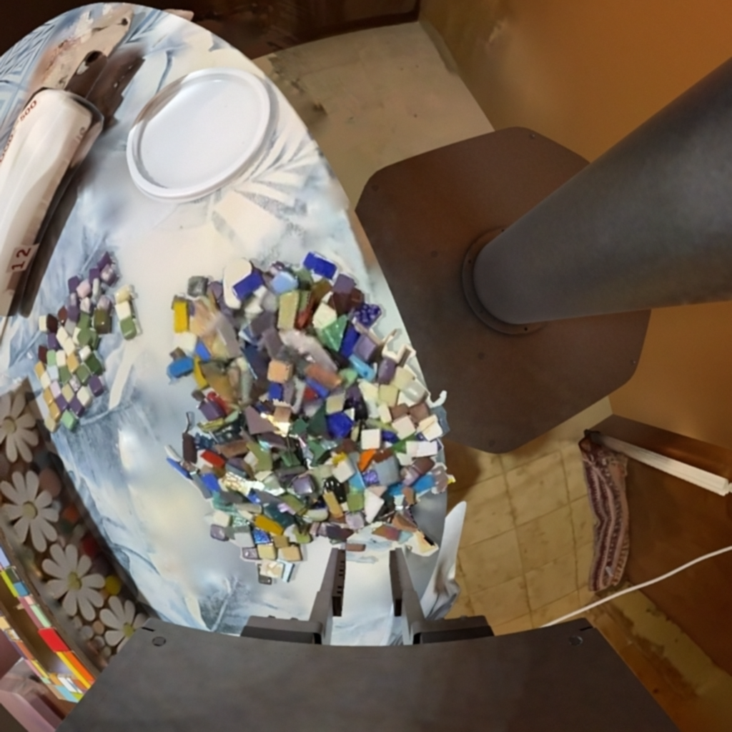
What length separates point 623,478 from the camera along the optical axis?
35.10 inches

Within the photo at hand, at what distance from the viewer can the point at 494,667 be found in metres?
0.076

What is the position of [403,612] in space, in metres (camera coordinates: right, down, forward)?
(0.015, 0.099, 0.128)

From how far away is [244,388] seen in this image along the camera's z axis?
223 millimetres

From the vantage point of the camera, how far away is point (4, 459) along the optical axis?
0.189 metres

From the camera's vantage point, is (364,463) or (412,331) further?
(412,331)

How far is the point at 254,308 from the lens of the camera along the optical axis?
0.729 ft

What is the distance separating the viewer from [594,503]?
3.360 feet

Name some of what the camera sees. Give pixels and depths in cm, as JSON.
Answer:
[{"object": "white glue bottle", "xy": [51, 161], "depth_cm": 18.2}, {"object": "white round lid", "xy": [175, 151], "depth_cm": 22.3}]

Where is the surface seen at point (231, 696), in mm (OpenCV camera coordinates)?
(-34, 83, 64)

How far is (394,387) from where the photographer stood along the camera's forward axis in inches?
9.11

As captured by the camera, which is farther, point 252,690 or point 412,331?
point 412,331

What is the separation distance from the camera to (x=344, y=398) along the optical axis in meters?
0.222

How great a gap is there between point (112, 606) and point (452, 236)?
2.272ft

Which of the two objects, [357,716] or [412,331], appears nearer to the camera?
[357,716]

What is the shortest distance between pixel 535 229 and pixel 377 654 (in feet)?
1.340

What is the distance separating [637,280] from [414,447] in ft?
0.730

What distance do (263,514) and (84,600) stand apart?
179 mm
